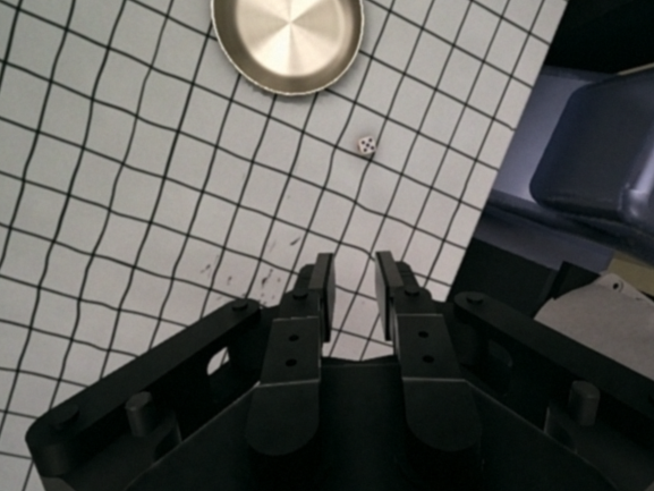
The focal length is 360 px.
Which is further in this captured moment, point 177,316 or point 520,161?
point 520,161

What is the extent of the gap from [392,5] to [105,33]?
0.263 metres

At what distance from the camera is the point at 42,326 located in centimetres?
37.1

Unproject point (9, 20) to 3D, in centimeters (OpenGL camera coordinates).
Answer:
(-26.4, 19.0, -30.8)

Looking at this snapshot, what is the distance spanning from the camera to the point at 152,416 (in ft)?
0.264

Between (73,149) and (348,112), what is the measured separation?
258 mm

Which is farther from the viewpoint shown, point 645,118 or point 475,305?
point 645,118

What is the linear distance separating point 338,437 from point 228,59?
349mm

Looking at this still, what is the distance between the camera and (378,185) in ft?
1.215

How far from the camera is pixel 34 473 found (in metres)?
0.405

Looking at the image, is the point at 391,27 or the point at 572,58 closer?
the point at 391,27

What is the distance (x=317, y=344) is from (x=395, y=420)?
0.93 inches

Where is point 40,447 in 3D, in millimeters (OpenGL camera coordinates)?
(-51, -36, -70)

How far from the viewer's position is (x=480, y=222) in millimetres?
772

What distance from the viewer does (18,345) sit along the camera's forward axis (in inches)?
14.68

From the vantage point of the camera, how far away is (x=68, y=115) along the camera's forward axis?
0.329 metres

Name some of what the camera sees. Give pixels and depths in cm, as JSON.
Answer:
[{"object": "silver metal plate", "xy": [277, 34], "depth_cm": 32.8}]

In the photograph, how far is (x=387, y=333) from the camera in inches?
5.06
